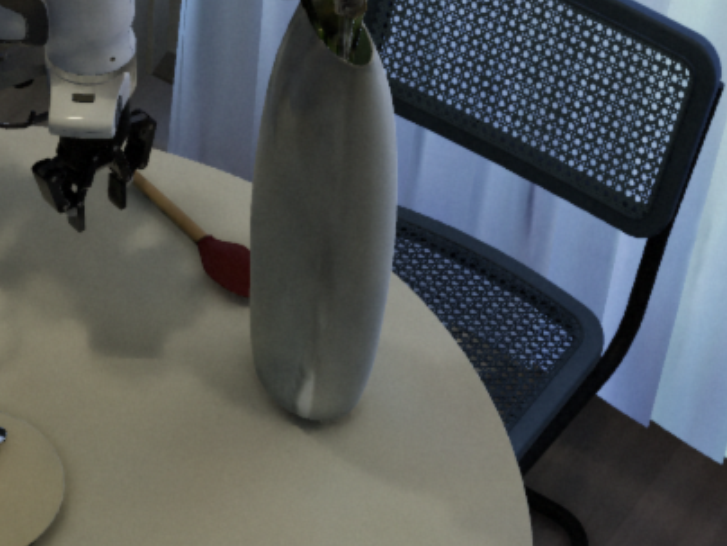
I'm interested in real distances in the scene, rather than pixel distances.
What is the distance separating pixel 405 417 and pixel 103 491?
31.5 centimetres

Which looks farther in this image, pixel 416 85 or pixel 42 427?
pixel 416 85

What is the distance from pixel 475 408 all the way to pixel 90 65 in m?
0.519

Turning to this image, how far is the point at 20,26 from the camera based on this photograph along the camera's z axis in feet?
7.734

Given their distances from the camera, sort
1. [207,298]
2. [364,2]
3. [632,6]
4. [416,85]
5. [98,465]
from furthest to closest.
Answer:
[416,85]
[632,6]
[207,298]
[98,465]
[364,2]

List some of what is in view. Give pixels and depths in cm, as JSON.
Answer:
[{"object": "chair", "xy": [596, 197], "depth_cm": 299.1}, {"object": "vase", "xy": [319, 321], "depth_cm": 236.9}, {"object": "red spatula", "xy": [234, 267], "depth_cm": 262.7}]

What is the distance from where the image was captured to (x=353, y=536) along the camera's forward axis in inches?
94.33

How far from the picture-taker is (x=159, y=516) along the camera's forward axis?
7.859ft

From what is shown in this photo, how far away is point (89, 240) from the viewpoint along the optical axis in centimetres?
266.2

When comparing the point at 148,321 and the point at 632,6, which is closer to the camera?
the point at 148,321

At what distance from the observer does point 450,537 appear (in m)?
2.404

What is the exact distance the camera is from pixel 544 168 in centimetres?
301.7

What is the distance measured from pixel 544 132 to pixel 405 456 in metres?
0.653

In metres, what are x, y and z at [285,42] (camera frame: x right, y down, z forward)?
(-0.071, -0.209, 2.275)

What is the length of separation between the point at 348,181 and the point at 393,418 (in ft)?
1.134

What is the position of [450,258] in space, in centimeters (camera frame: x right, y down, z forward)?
(10.8, -1.8, 312.7)

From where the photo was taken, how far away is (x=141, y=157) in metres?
2.555

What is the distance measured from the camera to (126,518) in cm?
239.1
